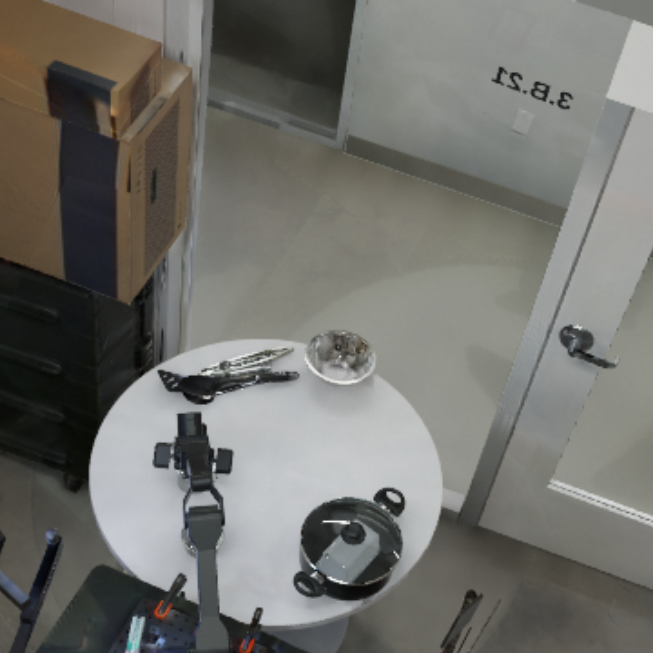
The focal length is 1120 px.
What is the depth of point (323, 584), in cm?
264.5
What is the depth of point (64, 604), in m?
3.338
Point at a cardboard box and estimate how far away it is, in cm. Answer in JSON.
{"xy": [87, 189], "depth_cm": 271.1}
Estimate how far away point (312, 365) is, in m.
3.151
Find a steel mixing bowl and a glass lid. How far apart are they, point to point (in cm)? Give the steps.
Steel mixing bowl: pixel (323, 352), depth ≈ 319.8 cm
Glass lid: pixel (345, 548), depth ≈ 265.4 cm
Offset in the image plane ≈ 47.4 cm
Depth offset = 319.8 - 265.4 = 54.4 cm
Distance = √(offset in the image plane² + depth offset²) = √(47.4² + 54.4²) = 72.2 cm
